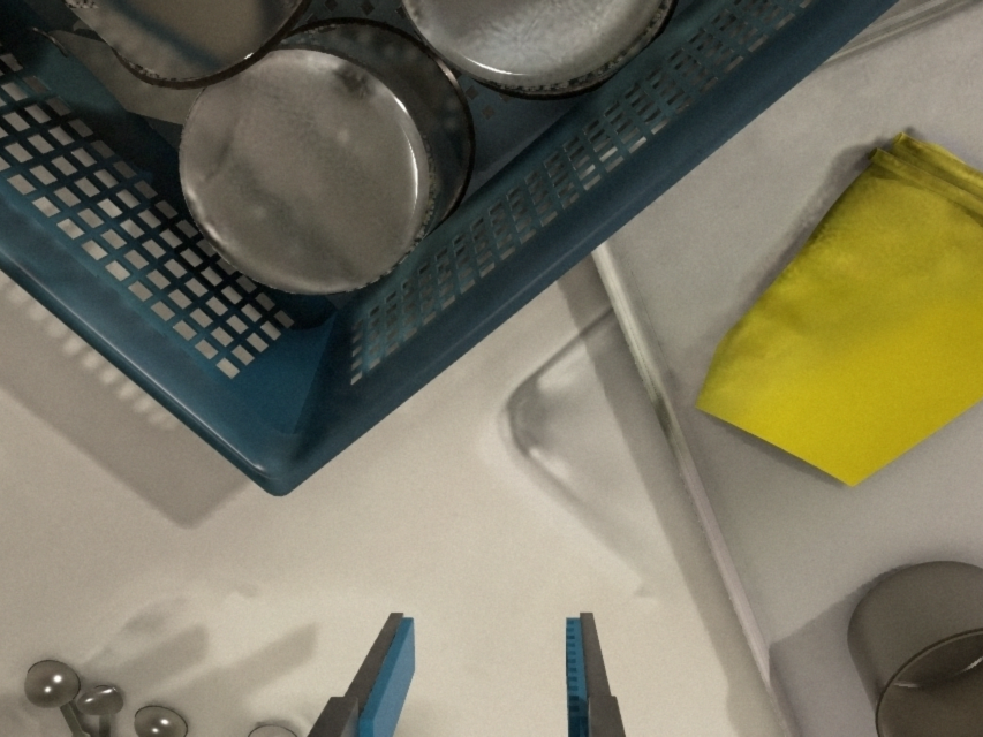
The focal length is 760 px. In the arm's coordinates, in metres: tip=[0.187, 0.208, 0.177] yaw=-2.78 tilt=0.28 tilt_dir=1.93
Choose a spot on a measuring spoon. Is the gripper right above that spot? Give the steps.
Measuring spoon: pixel (50, 690)
Where the gripper would land: (513, 421)
Error right in the image: about -0.231 m
Error up in the image: about -0.145 m
Image right, in the arm's axes = (cos(yaw), sin(yaw)) = (cos(-2.78), sin(-2.78)) = (-0.935, -0.354)
Image up, in the arm's axes = (-sin(yaw), cos(yaw)) = (0.354, -0.935)
Move = error right * image right + error up * image up = -0.231 * (-0.935, -0.354) + (-0.145) * (0.354, -0.935) = (0.165, 0.217) m
New position = tip + move = (0.187, 0.208) + (0.165, 0.217) = (0.352, 0.425) m
Distance to move = sqrt(0.165^2 + 0.217^2) = 0.273 m
Lined up (within 0.02 m)? 0.273 >= 0.02, so no
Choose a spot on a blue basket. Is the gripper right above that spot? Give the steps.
Blue basket: pixel (294, 393)
Where the gripper would land: (513, 421)
Error right in the image: about -0.076 m
Error up in the image: about 0.035 m
Image right, in the arm's axes = (cos(yaw), sin(yaw)) = (cos(-2.78), sin(-2.78)) = (-0.935, -0.354)
Image up, in the arm's axes = (-sin(yaw), cos(yaw)) = (0.354, -0.935)
Move = error right * image right + error up * image up = -0.076 * (-0.935, -0.354) + 0.035 * (0.354, -0.935) = (0.083, -0.006) m
New position = tip + move = (0.187, 0.208) + (0.083, -0.006) = (0.270, 0.202) m
Distance to move = sqrt(0.083^2 + (-0.006)^2) = 0.083 m
Lined up (within 0.02 m)? 0.083 >= 0.02, so no
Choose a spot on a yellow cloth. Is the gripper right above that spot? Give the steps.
Yellow cloth: pixel (868, 295)
Where the gripper would land: (513, 421)
Error right in the image: about 0.139 m
Error up in the image: about 0.061 m
Image right, in the arm's axes = (cos(yaw), sin(yaw)) = (cos(-2.78), sin(-2.78)) = (-0.935, -0.354)
Image up, in the arm's axes = (-sin(yaw), cos(yaw)) = (0.354, -0.935)
Move = error right * image right + error up * image up = 0.139 * (-0.935, -0.354) + 0.061 * (0.354, -0.935) = (-0.108, -0.106) m
New position = tip + move = (0.187, 0.208) + (-0.108, -0.106) = (0.079, 0.102) m
Distance to move = sqrt((-0.108)^2 + (-0.106)^2) = 0.151 m
Lined up (within 0.02 m)? 0.151 >= 0.02, so no
